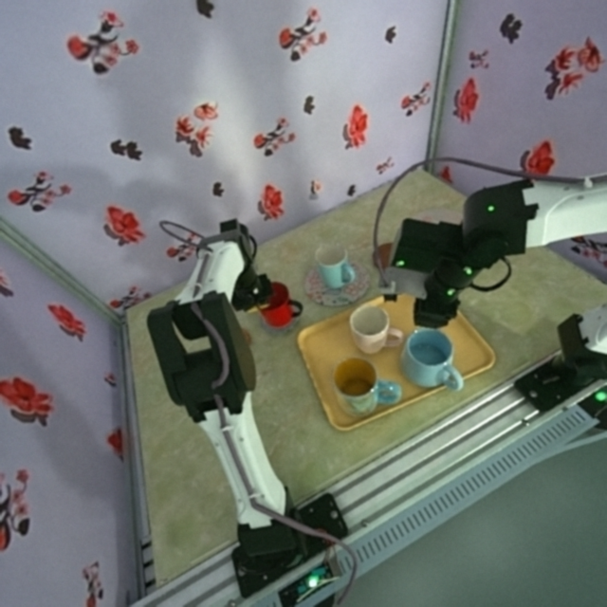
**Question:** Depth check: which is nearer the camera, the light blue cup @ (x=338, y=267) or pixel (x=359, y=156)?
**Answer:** The light blue cup @ (x=338, y=267)

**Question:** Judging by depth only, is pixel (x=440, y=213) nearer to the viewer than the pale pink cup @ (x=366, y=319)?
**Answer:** No

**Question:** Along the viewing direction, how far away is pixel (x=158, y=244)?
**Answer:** 90.6 centimetres

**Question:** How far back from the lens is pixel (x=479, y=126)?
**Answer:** 88.9 centimetres

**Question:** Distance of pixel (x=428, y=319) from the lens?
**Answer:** 54.0 centimetres

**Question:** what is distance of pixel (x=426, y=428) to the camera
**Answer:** 61.8 centimetres

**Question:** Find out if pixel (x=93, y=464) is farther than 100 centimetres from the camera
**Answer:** No

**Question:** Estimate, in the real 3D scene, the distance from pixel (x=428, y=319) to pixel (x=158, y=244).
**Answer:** 75.8 centimetres

